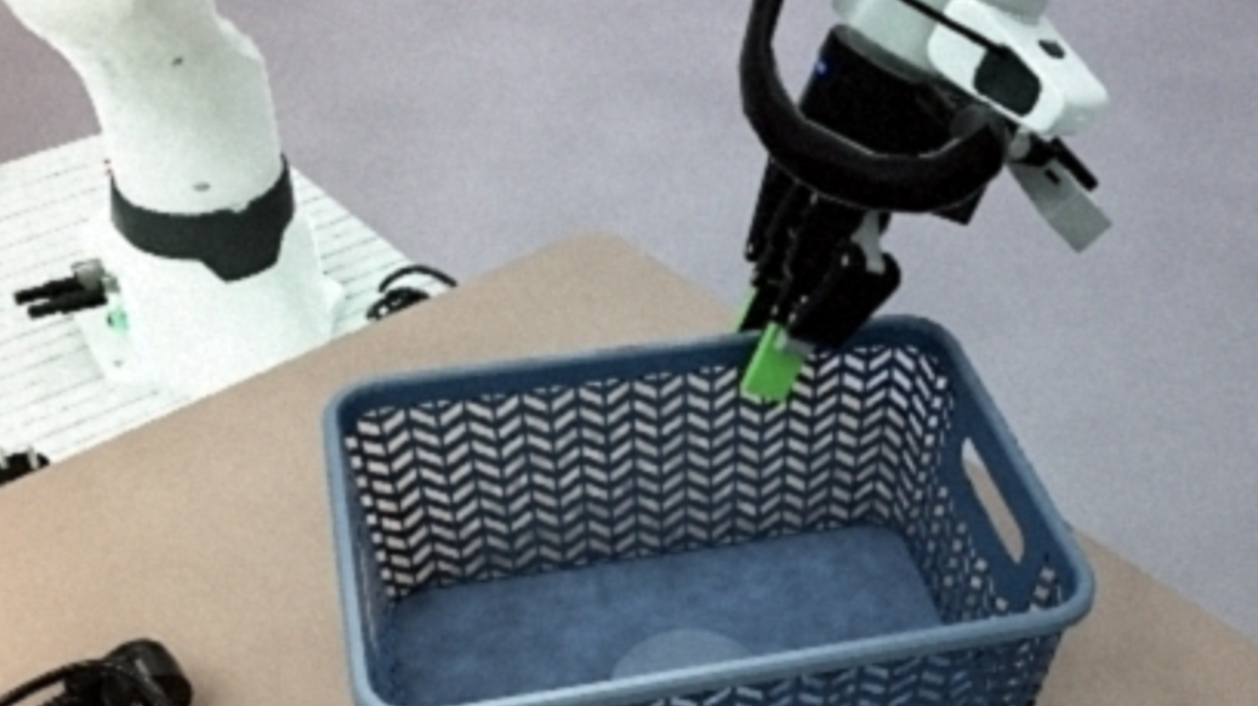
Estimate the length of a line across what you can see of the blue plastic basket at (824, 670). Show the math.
True size ≈ 31.1 cm
Edges: (345, 645), (1066, 525)
Size in the image = √((1066 − 345)² + (645 − 525)²) = 731 px
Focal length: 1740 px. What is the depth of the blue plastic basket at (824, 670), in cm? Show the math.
Depth = focal length × true size ÷ size in the image = 1740 × 31.1 ÷ 731 = 74.0 cm
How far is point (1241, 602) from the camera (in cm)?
223.1
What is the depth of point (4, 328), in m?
1.276
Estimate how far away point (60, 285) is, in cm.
123.0
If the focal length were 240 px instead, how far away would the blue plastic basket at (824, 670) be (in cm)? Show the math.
Depth = focal length × true size ÷ size in the image = 240 × 31.1 ÷ 731 = 10.2 cm
